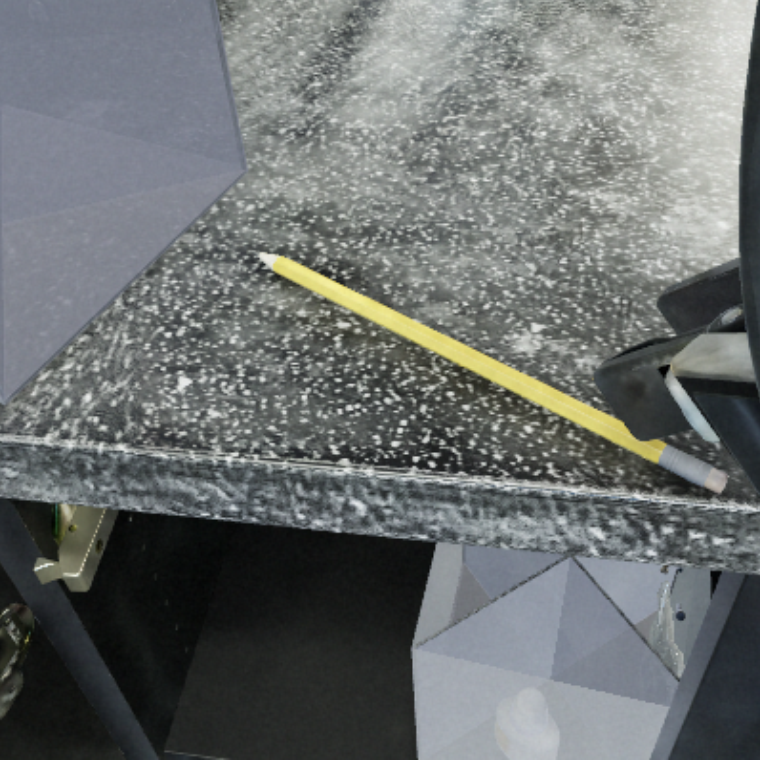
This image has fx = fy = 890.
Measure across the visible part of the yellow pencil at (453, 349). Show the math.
Actual size ≈ 18.7 cm
Opposite edges: (254, 250), (725, 485)
Size in the image = √((725 - 254)² + (485 - 250)²) = 526 px
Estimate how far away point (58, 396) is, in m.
0.30
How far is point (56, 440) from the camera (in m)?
0.29
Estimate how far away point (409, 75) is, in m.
0.45
